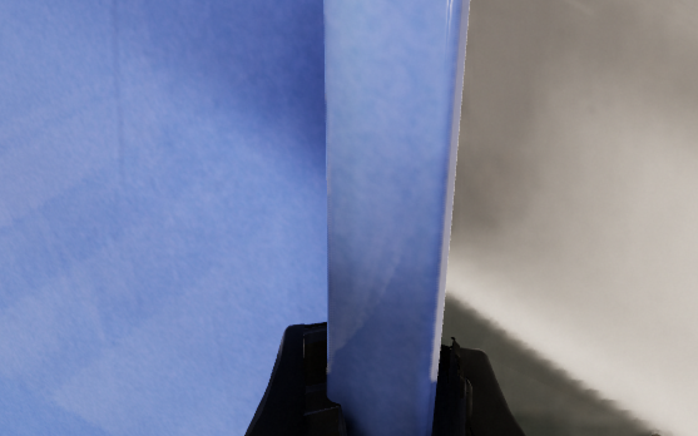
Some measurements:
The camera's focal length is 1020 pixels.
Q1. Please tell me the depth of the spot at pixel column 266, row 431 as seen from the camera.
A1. About 114mm from the camera.

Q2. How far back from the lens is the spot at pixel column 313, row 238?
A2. Roughly 148mm from the viewpoint.

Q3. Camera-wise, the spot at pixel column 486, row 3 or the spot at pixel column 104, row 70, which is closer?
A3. The closer one is the spot at pixel column 104, row 70.

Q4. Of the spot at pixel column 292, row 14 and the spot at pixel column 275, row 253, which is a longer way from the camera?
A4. It would be the spot at pixel column 275, row 253.

